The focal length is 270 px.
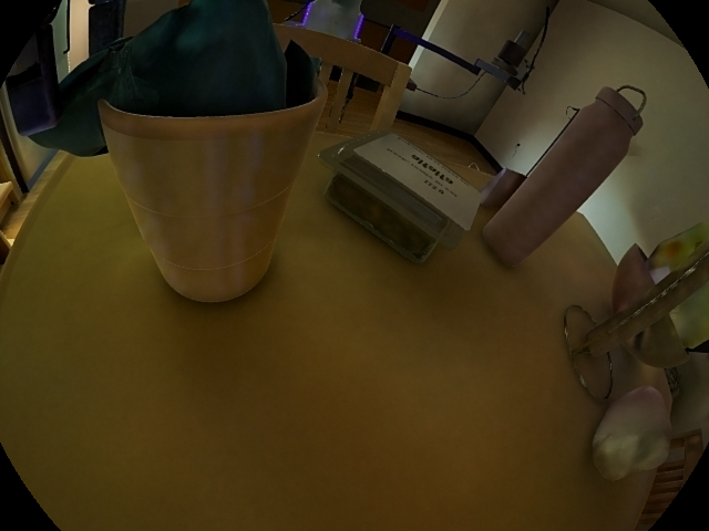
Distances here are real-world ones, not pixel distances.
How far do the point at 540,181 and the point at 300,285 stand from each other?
0.871 feet

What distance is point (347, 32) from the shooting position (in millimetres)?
528

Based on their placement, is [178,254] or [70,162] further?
[70,162]

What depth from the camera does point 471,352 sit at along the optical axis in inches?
8.39

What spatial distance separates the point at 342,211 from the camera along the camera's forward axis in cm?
26.1

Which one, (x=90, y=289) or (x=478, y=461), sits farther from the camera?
(x=478, y=461)

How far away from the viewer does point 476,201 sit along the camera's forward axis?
0.817ft

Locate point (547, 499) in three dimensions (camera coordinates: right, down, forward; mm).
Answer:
(179, 217, 139)

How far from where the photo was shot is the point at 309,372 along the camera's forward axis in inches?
6.37

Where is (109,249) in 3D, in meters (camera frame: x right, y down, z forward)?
(-0.190, -0.012, 0.151)

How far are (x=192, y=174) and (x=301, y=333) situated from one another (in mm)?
127

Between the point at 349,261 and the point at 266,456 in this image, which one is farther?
the point at 349,261

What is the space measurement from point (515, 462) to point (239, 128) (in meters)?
0.283

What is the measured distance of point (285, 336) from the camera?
17.0cm

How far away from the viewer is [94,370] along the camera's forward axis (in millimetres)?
105

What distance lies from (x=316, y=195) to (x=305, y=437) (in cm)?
21.2

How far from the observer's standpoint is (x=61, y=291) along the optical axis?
4.58 inches

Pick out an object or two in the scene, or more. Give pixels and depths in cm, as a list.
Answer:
- pink bottle [526,217]: 26.1 cm
- cup [206,224]: 10.0 cm
- cylinder [628,324]: 21.7 cm
- food container [340,186]: 24.2 cm
